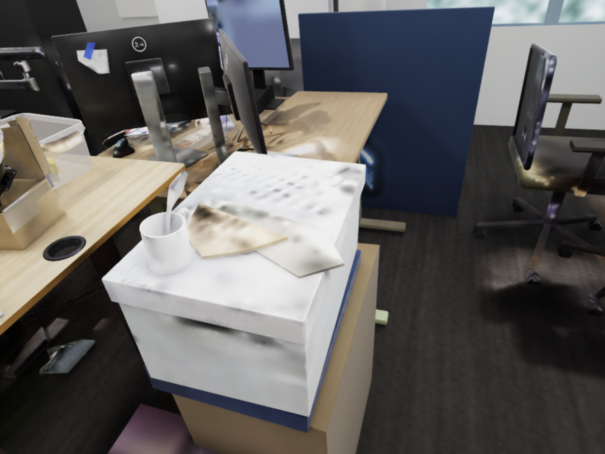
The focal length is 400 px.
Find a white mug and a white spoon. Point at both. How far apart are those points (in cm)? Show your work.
White mug: pixel (168, 260), depth ≈ 61.3 cm
White spoon: pixel (182, 178), depth ≈ 63.0 cm
Difference in the image plane ≈ 13.1 cm
Depth difference = 63.0 - 61.3 = 1.7 cm
Total distance = √(difference in the image plane² + depth difference²) = √(13.1² + 1.7²) = 13.2 cm
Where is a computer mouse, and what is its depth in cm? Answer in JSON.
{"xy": [123, 147], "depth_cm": 166.5}
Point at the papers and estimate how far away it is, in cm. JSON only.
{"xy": [321, 252], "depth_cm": 65.5}
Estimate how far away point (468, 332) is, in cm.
169.1
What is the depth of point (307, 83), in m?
2.16
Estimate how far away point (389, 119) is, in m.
2.14
